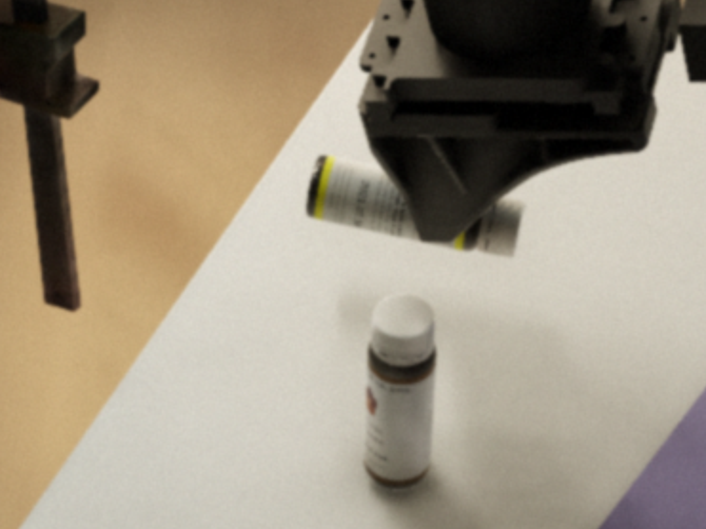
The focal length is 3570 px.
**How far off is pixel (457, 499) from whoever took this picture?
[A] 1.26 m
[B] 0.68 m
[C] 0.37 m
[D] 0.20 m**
A

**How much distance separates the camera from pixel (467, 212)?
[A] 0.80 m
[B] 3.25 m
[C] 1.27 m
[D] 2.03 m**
C

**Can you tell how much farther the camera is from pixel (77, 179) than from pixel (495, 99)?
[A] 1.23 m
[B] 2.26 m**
A

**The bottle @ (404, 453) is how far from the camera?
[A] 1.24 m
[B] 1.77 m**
A

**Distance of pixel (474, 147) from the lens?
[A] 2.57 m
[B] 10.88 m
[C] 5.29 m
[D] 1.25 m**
D

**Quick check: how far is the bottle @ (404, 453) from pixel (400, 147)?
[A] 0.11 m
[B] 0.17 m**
A

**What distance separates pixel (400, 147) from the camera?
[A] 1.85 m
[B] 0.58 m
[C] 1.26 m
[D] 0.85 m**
C

